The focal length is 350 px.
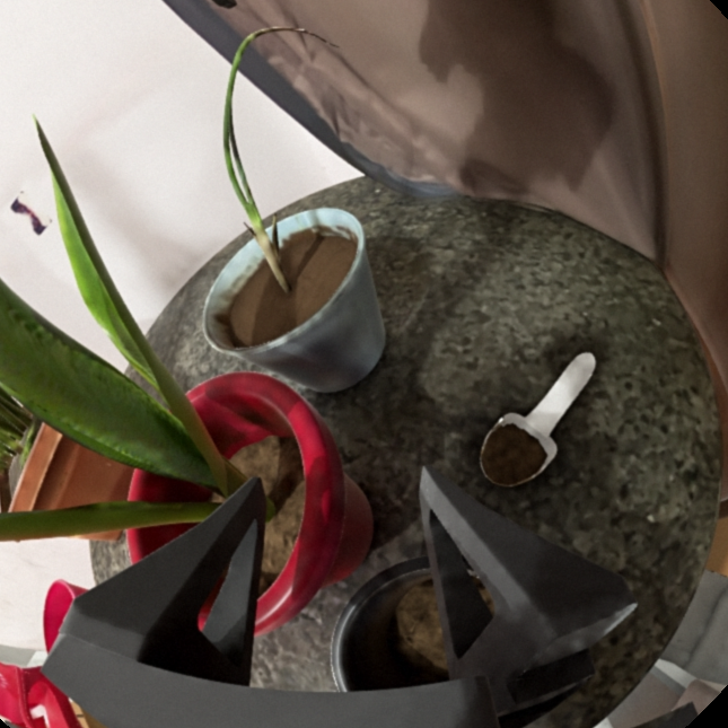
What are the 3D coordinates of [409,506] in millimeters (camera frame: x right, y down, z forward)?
(32, 100, 231)

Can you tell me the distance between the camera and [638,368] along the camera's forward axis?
0.672 feet

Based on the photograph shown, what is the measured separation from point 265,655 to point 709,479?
348 millimetres

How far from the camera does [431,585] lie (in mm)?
159

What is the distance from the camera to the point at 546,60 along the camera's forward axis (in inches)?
6.40

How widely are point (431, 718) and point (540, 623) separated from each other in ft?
0.071

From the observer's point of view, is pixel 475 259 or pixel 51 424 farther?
pixel 475 259

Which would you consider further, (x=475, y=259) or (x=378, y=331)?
(x=475, y=259)

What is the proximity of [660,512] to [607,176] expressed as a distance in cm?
25.7

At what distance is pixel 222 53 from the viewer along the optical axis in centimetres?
27.6

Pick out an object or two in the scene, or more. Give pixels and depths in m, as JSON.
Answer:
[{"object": "white scoop", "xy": [517, 444], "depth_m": 0.211}, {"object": "sprout", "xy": [251, 207], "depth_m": 0.209}, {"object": "green snake plant", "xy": [54, 377], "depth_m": 0.072}]

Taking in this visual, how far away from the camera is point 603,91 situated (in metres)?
0.152

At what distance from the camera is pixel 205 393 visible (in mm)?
187

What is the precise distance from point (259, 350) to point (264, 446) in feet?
0.213

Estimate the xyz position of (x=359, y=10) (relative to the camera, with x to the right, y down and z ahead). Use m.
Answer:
(0.001, -0.317, 0.197)

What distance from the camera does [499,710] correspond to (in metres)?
0.042

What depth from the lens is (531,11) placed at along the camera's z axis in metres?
0.132

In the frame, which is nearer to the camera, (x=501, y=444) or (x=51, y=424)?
(x=51, y=424)
